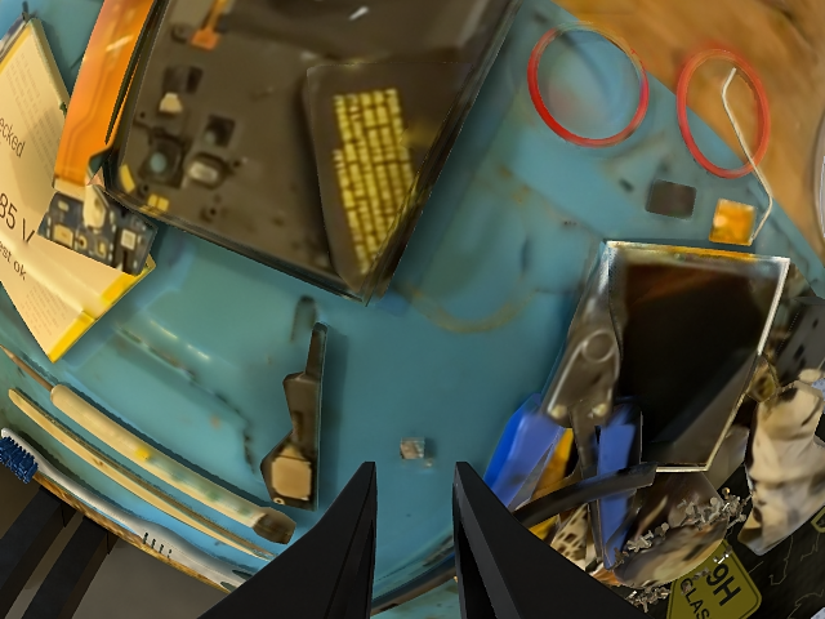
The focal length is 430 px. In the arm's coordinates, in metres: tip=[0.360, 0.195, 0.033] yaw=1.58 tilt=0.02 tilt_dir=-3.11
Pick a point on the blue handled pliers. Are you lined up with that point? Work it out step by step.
Blue handled pliers: pixel (588, 374)
Where the gripper would land: (414, 433)
Gap right in the image ≈ 0.044 m
Gap up in the image ≈ 0.026 m
Image right, in the arm's axes = (cos(yaw), sin(yaw)) = (cos(1.58), sin(1.58)) = (-0.009, 1.000)
Image up, in the arm's axes = (-sin(yaw), cos(yaw)) = (-1.000, -0.009)
Move = gap right × image right + gap up × image up = 0.044 × (-0.009, 1.000) + 0.026 × (-1.000, -0.009) = (-0.026, 0.044) m
Target = tip + move = (0.360, 0.195) + (-0.026, 0.044) = (0.334, 0.239) m
Distance to move = √((-0.026)² + 0.044²) = 0.051 m
Lined up (within 0.02 m)? 0.051 ≥ 0.02, so no
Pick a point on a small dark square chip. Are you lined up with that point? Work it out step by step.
Small dark square chip: pixel (677, 201)
Where the gripper would land: (414, 433)
Gap right in the image ≈ 0.068 m
Gap up in the image ≈ 0.070 m
Image right, in the arm's axes = (cos(yaw), sin(yaw)) = (cos(1.58), sin(1.58)) = (-0.009, 1.000)
Image up, in the arm's axes = (-sin(yaw), cos(yaw)) = (-1.000, -0.009)
Move = gap right × image right + gap up × image up = 0.068 × (-0.009, 1.000) + 0.070 × (-1.000, -0.009) = (-0.071, 0.067) m
Target = tip + move = (0.360, 0.195) + (-0.071, 0.067) = (0.289, 0.262) m
Distance to move = √((-0.071)² + 0.067²) = 0.098 m
Lined up (within 0.02 m)? 0.098 ≥ 0.02, so no
